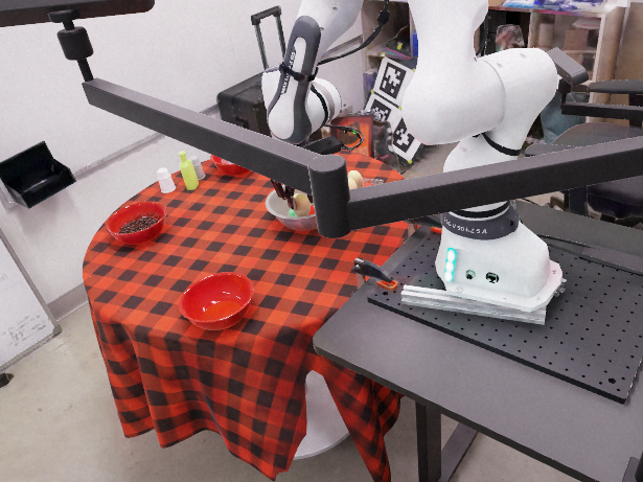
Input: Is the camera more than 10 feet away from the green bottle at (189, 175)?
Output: No.
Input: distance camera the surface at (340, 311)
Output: Around 3 feet.
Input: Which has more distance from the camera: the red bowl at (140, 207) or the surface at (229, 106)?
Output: The surface at (229, 106).
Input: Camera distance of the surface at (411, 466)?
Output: Around 6 feet.
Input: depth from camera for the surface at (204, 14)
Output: Around 8 feet.
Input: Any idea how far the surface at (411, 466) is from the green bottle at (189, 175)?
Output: Around 4 feet.
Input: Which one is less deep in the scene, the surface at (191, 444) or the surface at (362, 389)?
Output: The surface at (362, 389).
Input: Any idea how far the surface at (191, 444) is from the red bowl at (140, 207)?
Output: Around 3 feet.
